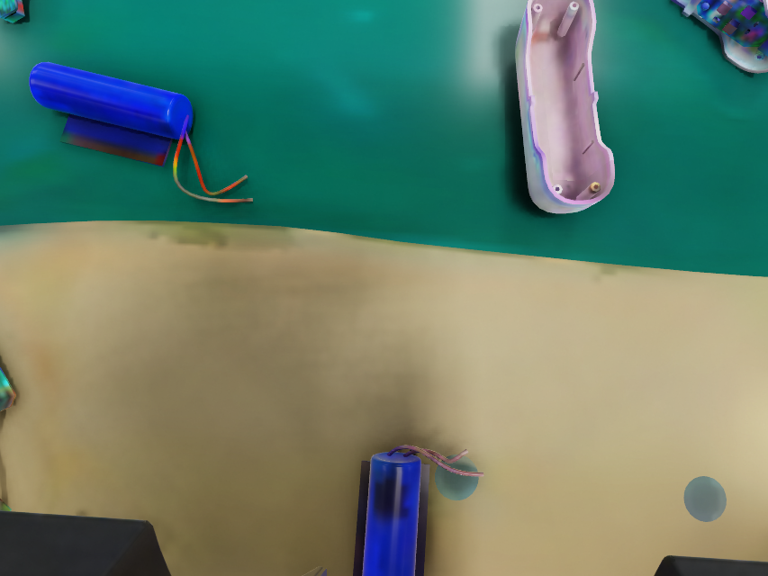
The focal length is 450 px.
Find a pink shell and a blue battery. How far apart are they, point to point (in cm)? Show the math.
Pink shell: at (550, 54), depth ≈ 20.6 cm
Blue battery: at (406, 482), depth ≈ 15.6 cm
Difference in the image plane ≈ 18.7 cm
Depth difference = 20.6 - 15.6 = 5.0 cm
Distance = √(difference in the image plane² + depth difference²) = √(18.7² + 5.0²) = 19.4 cm
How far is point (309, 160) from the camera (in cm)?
20.1
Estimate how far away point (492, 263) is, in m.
0.186
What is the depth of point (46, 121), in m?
0.199
